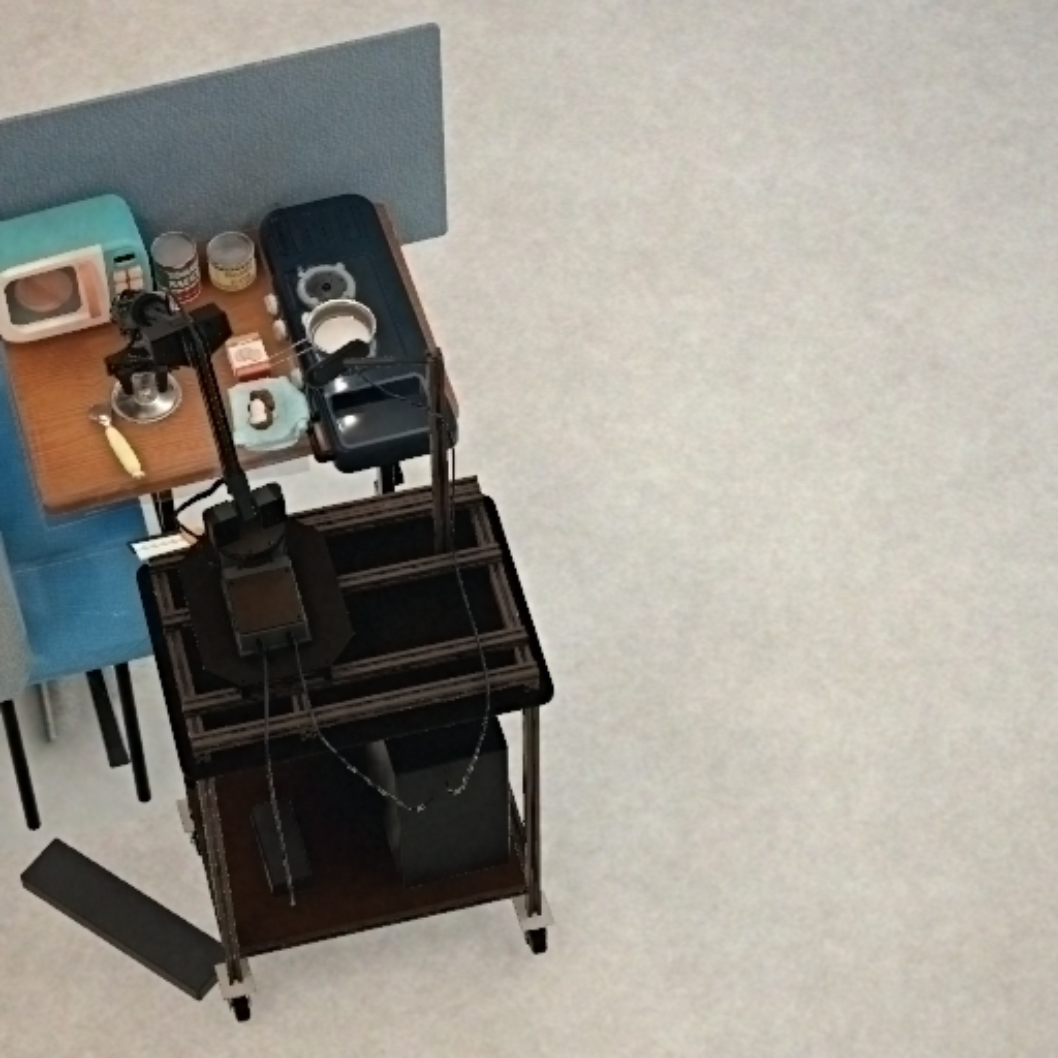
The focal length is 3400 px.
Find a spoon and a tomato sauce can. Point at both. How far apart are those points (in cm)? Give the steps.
Spoon: pixel (120, 445), depth ~ 465.1 cm
Tomato sauce can: pixel (187, 286), depth ~ 480.5 cm
Offset in the image plane ~ 24.0 cm
Depth offset = 480.5 - 465.1 = 15.4 cm
Straight-line distance = sqrt(offset in the image plane**2 + depth offset**2) = sqrt(24.0**2 + 15.4**2) = 28.5 cm
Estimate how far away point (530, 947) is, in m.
4.97
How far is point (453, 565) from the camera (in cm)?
455.0
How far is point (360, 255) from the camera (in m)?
4.83
